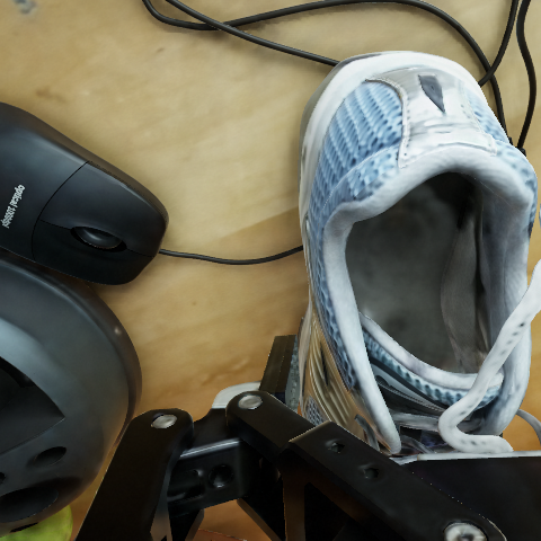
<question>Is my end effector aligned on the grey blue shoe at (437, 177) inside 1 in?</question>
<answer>No</answer>
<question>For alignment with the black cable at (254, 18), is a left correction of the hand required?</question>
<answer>Yes</answer>
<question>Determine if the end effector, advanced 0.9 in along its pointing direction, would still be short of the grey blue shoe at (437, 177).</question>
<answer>Yes</answer>
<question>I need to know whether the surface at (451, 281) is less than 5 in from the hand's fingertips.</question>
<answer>Yes</answer>
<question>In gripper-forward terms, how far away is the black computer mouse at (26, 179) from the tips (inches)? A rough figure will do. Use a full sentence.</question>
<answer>The axial distance from the jaws to the black computer mouse at (26, 179) is 2 in.</answer>
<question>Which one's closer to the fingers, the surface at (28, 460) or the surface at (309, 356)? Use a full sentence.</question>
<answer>Of the surface at (28, 460) and the surface at (309, 356), the fingers are closer to the surface at (309, 356).</answer>
